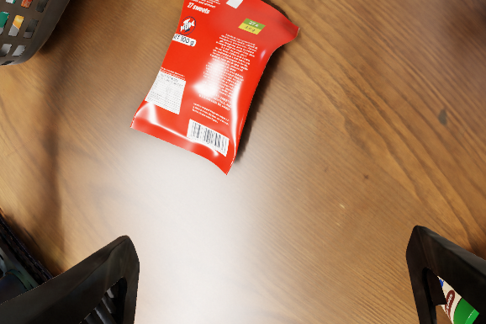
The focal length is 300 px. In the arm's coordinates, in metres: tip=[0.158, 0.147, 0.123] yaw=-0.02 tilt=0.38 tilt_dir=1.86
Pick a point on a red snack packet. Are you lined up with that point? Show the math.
Red snack packet: at (230, 55)
Where the gripper would land: (293, 169)
Error right in the image ≈ -0.048 m
Error up in the image ≈ 0.099 m
Image right, in the arm's axes = (cos(yaw), sin(yaw)) = (cos(-0.02), sin(-0.02)) = (1.000, -0.020)
Image up, in the arm's axes = (-sin(yaw), cos(yaw)) = (0.020, 1.000)
Move = error right · image right + error up · image up = -0.048 · (1.000, -0.020) + 0.099 · (0.020, 1.000) = (-0.046, 0.100) m
Goal = tip + move = (0.158, 0.147) + (-0.046, 0.100) = (0.112, 0.247) m
Length of the move = √((-0.046)² + 0.100²) = 0.110 m
Lined up (within 0.02 m)? 0.110 ≥ 0.02, so no
